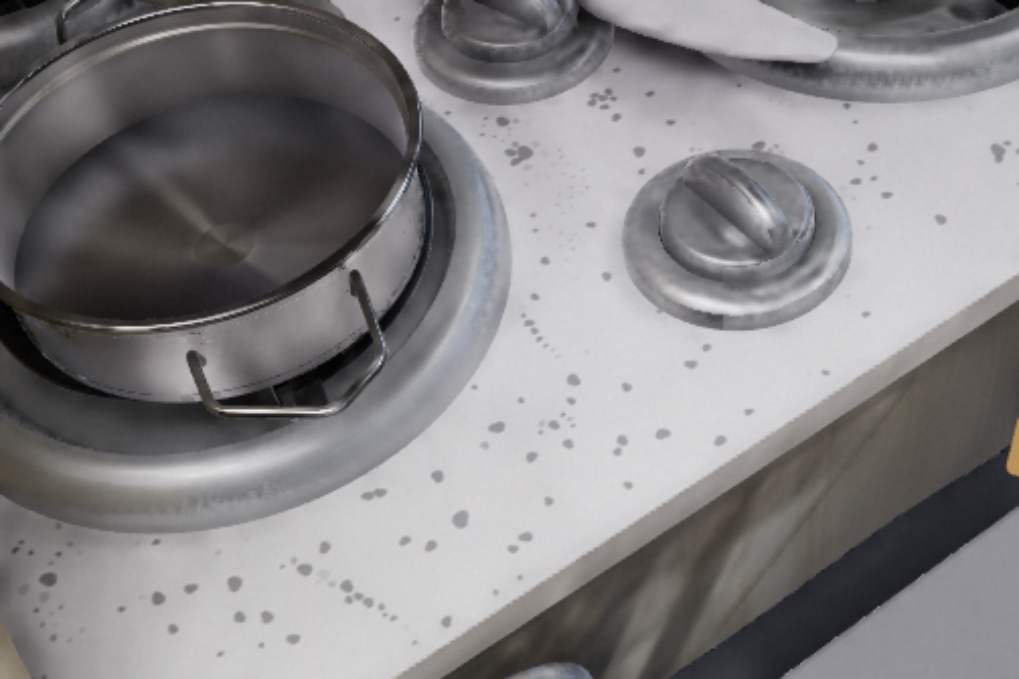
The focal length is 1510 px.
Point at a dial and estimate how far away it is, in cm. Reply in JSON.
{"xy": [750, 207], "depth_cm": 33.2}
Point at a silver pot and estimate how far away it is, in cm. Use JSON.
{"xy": [120, 181], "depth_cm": 34.1}
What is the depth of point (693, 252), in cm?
33.7
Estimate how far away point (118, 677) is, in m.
0.29
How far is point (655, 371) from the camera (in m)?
0.33
